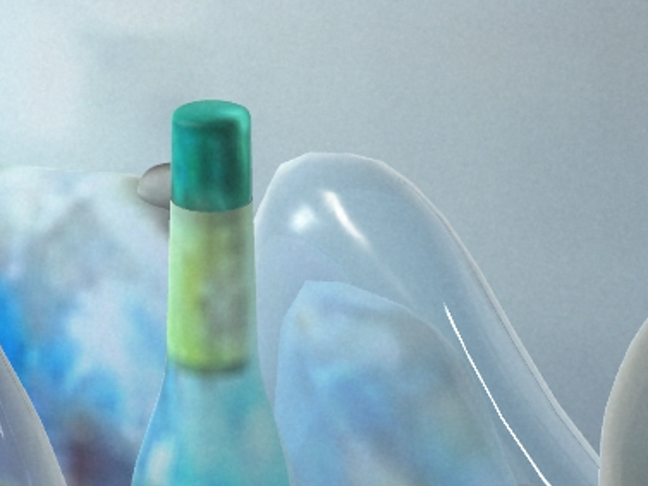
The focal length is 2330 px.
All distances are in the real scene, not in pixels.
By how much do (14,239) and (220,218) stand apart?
96 mm

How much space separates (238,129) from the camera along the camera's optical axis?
2.015ft

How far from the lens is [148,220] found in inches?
27.04

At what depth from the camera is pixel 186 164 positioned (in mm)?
617

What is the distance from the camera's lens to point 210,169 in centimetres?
61.5

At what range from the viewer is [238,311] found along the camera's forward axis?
63.2 centimetres

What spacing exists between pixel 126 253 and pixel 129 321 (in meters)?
0.020

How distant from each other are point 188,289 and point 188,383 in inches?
1.09

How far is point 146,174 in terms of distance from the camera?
68.9 centimetres

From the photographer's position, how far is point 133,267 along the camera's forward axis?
0.685 metres

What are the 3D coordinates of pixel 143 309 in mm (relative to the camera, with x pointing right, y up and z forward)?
(-53, -20, 686)

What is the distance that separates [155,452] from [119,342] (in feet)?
0.174

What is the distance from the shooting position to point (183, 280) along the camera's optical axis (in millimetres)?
629

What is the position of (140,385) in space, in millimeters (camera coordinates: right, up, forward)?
(-55, -42, 691)

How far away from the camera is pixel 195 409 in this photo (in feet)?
2.096

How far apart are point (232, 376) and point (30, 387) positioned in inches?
3.51

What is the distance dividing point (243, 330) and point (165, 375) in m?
0.027

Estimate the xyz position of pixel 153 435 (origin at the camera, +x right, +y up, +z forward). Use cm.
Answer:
(-4.7, -5.4, 64.9)
